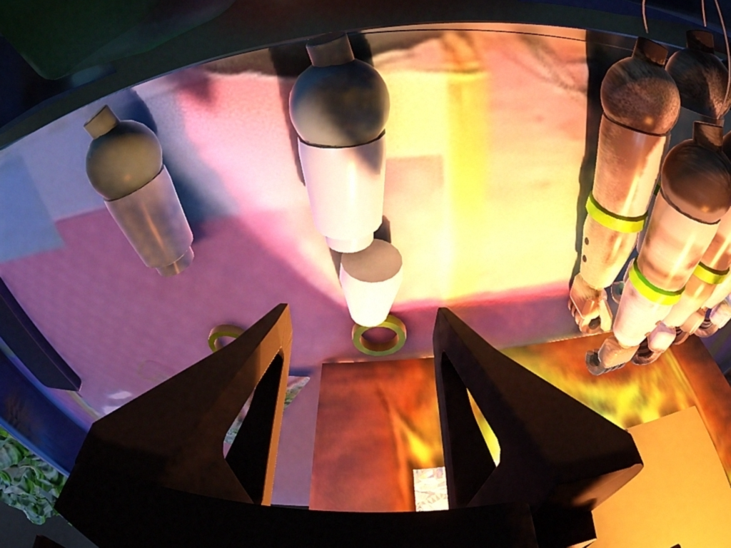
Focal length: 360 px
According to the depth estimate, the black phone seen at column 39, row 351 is ten inches from the camera.
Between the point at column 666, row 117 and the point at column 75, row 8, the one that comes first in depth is the point at column 666, row 117.
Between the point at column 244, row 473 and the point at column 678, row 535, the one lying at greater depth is the point at column 678, row 535.
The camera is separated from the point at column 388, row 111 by five inches.
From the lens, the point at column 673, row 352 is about eight inches away.
